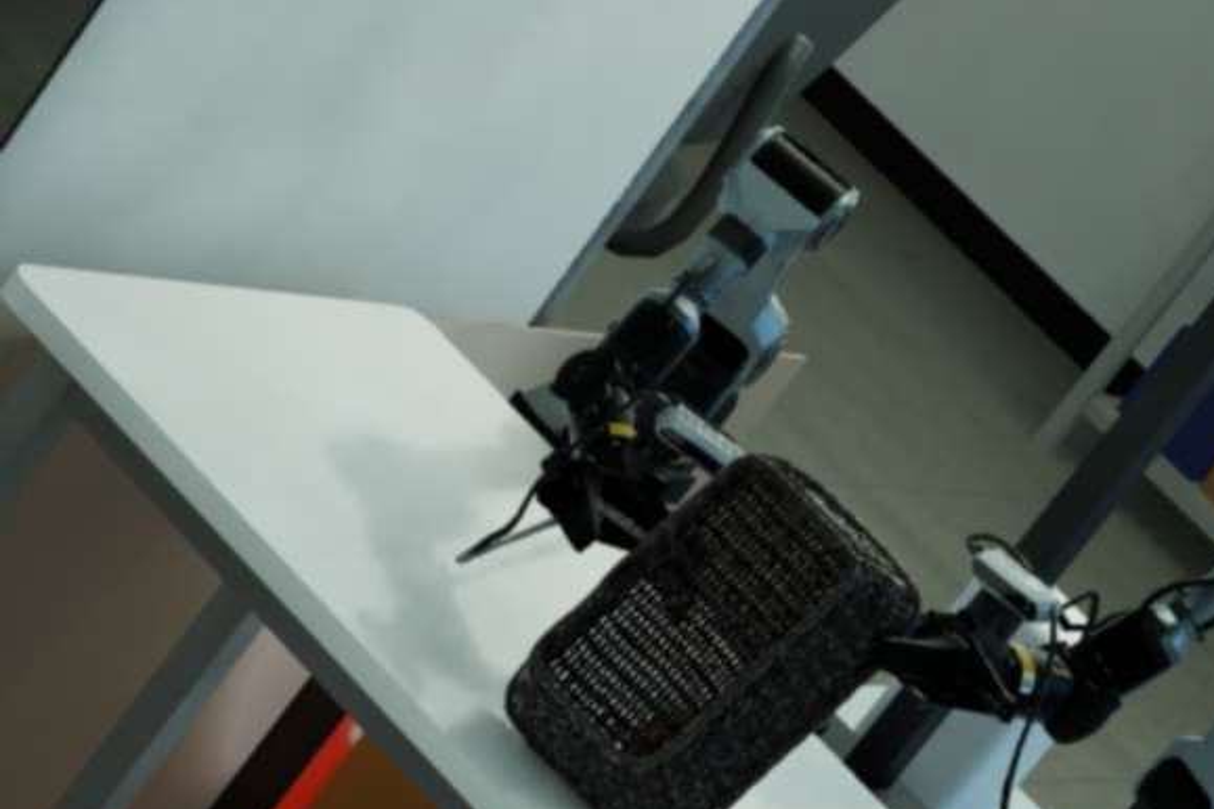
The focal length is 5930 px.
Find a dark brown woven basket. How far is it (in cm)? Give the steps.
Pixel: (755, 724)
Edges: (569, 787), (853, 515)
Size in the image = sqrt((853 - 569)^2 + (787 - 515)^2) = 393 px
True size ≈ 30.3 cm
Depth = focal length * true size / size in the image = 5930 * 30.3 / 393 = 457.2 cm
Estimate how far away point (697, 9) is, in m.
5.315
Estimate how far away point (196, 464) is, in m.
4.599
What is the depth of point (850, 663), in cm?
453.7
